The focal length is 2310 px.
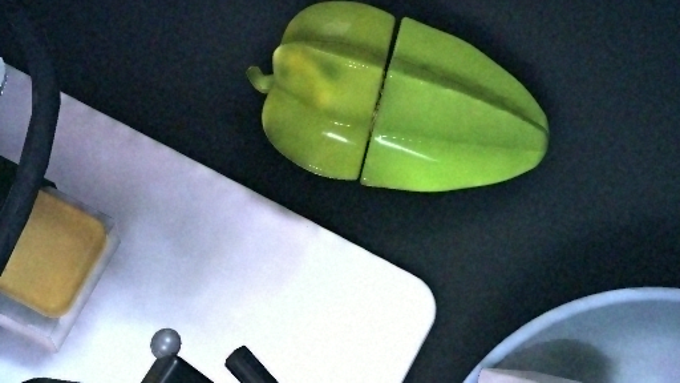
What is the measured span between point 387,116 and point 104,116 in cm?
8.4

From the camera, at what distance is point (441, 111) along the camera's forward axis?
23.83 inches

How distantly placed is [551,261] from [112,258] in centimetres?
12.0

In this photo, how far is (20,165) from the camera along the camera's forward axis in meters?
0.41

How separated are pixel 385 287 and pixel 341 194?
3.1 cm

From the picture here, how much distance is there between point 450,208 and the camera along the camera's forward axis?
638 mm

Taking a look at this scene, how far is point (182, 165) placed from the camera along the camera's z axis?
63.5cm

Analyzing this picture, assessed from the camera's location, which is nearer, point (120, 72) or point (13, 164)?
point (13, 164)

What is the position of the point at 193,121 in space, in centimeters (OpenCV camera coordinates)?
(-4.1, -1.9, 64.5)

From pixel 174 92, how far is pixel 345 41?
5.8cm

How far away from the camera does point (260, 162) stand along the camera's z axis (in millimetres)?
642

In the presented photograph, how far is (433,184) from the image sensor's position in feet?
2.00

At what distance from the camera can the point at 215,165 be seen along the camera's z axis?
64.1 cm

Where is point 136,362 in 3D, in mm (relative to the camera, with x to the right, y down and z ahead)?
(-55, 46, 618)

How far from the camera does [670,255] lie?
24.98 inches

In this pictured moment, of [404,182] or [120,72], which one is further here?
[120,72]

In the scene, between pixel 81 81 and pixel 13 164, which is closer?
pixel 13 164

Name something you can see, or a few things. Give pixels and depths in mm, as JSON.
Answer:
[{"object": "green star fruit", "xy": [446, 108], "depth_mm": 605}]
